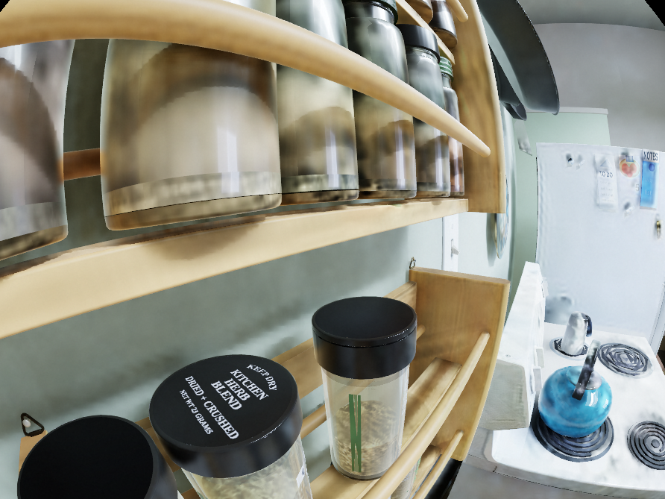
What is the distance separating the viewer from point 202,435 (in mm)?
57

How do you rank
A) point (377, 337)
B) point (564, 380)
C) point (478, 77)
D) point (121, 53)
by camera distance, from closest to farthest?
1. point (121, 53)
2. point (377, 337)
3. point (478, 77)
4. point (564, 380)

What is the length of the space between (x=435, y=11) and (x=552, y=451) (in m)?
0.737

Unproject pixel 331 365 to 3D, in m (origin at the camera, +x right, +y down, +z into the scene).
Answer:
(0.000, 0.049, 0.115)

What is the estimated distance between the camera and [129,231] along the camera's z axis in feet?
0.301

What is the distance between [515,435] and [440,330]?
472 millimetres

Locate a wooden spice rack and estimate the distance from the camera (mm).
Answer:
(238, 26), 36 mm

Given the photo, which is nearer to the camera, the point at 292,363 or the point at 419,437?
the point at 419,437

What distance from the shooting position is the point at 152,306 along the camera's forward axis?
10.0 cm

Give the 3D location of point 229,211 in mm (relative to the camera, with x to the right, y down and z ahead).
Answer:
(-19, -7, 51)

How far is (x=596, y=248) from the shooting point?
2.552 feet

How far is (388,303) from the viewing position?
141mm

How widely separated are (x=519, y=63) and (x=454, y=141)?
22.0cm

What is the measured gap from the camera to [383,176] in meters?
0.110

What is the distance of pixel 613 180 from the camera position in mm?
684

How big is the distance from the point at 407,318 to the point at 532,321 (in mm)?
551

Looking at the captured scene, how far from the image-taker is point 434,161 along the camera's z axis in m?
0.143

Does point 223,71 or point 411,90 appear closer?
point 223,71
